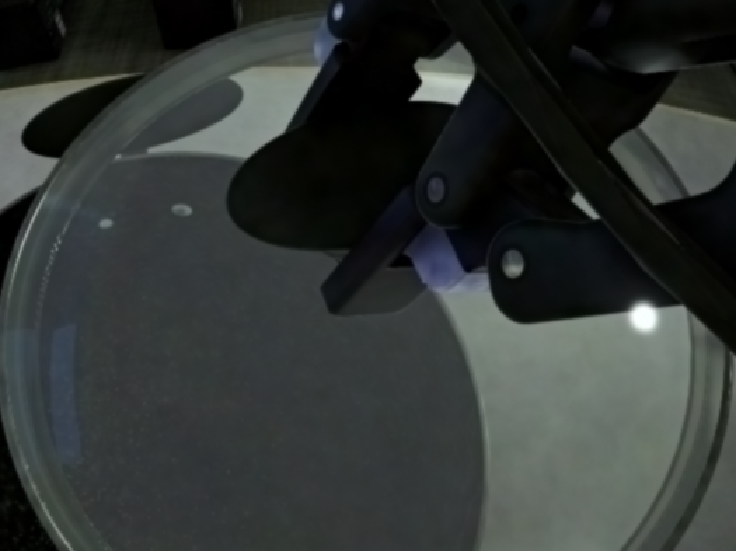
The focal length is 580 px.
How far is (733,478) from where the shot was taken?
11.17 inches

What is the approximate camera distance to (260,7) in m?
1.076

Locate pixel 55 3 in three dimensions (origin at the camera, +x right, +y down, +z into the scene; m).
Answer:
(-0.596, -0.560, 0.942)

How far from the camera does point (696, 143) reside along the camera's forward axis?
401mm

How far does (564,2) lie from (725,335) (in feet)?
0.143

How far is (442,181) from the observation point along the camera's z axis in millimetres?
89

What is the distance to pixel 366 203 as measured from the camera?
11.5cm

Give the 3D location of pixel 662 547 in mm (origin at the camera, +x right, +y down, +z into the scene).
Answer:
(81, 70, 130)

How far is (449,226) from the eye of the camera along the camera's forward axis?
90 mm

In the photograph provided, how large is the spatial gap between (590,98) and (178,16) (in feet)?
3.373

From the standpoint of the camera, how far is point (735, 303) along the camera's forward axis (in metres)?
0.047

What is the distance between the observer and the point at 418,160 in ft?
0.394

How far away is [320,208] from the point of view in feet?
0.374

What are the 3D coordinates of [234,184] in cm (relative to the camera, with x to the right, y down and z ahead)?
(-2.7, -1.9, 11.7)
